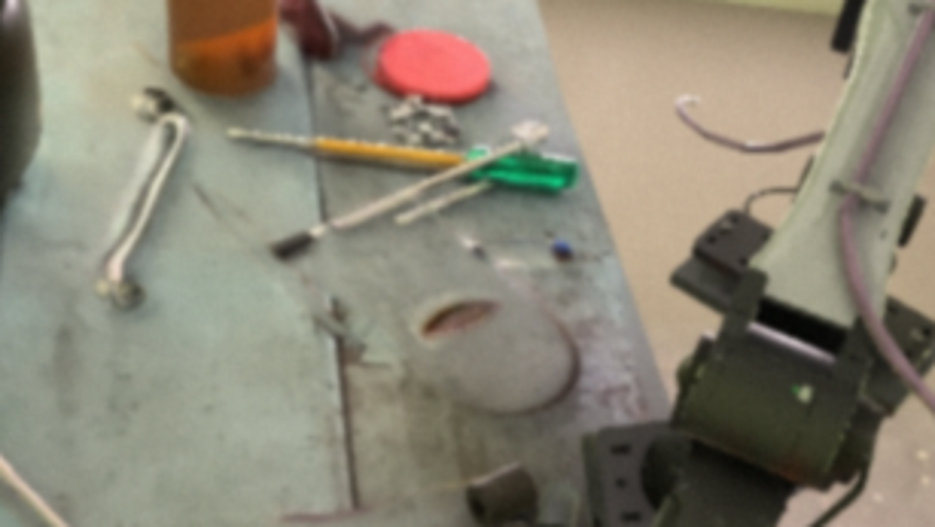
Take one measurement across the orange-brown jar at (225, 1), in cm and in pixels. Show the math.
True size ≈ 9.3 cm
Edges: (164, 1), (277, 1)
Apparent size = 277 - 164 = 113 px
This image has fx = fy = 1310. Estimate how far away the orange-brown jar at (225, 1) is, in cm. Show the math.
Distance from the camera = focal length × true size / apparent size = 1310 × 9.3 / 113 = 107.8 cm
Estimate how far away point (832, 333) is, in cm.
56.9
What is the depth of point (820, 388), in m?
0.554
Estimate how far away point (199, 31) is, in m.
1.100
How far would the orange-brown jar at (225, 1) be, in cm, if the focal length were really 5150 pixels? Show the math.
Distance from the camera = focal length × true size / apparent size = 5150 × 9.3 / 113 = 423.8 cm
